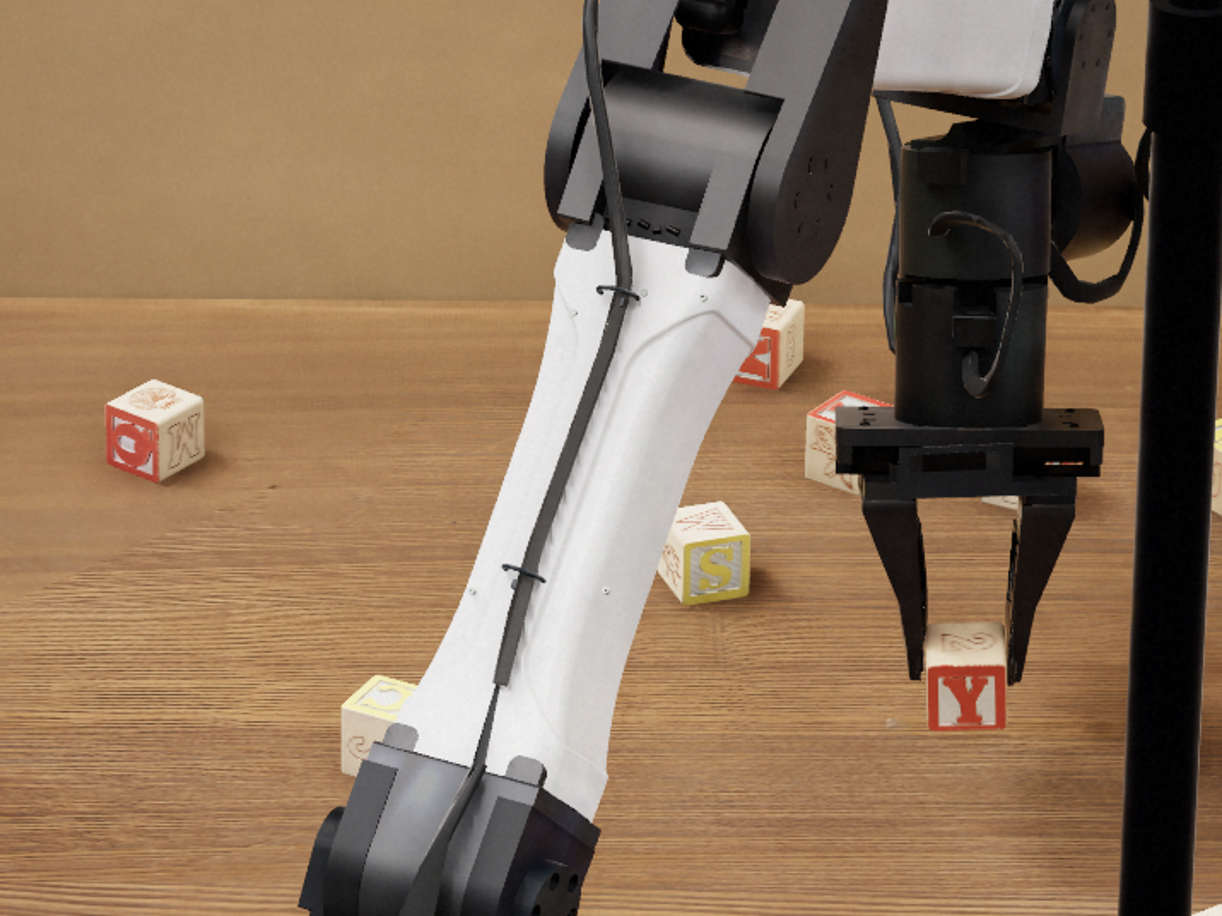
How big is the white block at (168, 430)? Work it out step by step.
Real size ≈ 4.1 cm
Endpoints: (106, 433), (203, 429)
Size in pixels = sqrt((203 - 106)^2 + (433 - 429)^2) = 97 px
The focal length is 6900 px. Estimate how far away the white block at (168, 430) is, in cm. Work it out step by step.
Distance = focal length * real size / size in pixels = 6900 * 4.1 / 97 = 291.6 cm
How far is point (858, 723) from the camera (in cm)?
275.4
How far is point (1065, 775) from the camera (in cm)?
272.2
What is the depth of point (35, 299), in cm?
307.1
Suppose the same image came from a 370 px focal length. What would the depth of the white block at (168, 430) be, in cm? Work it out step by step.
Distance = focal length * real size / size in pixels = 370 * 4.1 / 97 = 15.6 cm
